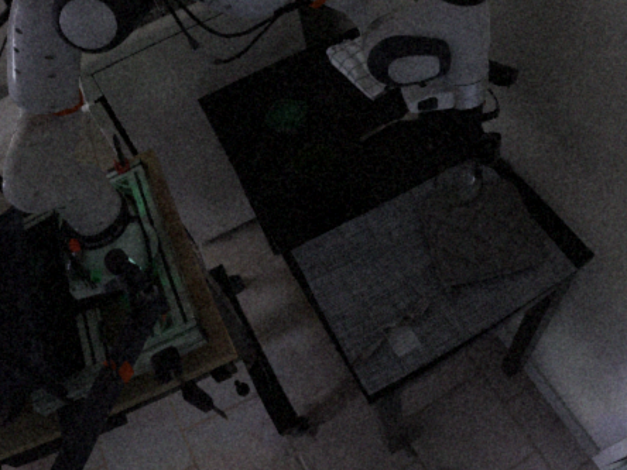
A straight line from the clear drinking glass at pixel 454,175 to the grey pot holder at pixel 480,251 would be 0.162 m long.
The camera is separated from the clear drinking glass at pixel 454,175 by 0.864 m.
The photo places the grey pot holder at pixel 480,251 at a depth of 0.928 m.
Ranking the grey woven placemat at pixel 359,267 and the point at 448,103 by depth, the farther comes out as the grey woven placemat at pixel 359,267.
